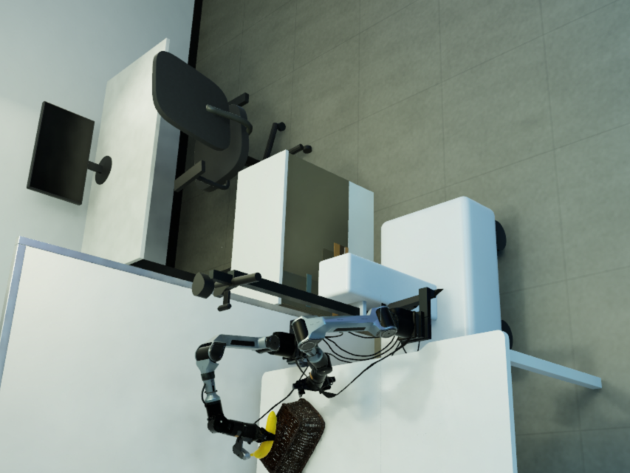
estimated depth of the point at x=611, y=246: 3.0 m
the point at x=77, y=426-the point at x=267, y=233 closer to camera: The point at x=77, y=426
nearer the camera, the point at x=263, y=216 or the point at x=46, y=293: The point at x=46, y=293
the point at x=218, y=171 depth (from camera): 4.4 m
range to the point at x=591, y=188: 3.1 m
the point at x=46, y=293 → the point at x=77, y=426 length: 0.5 m
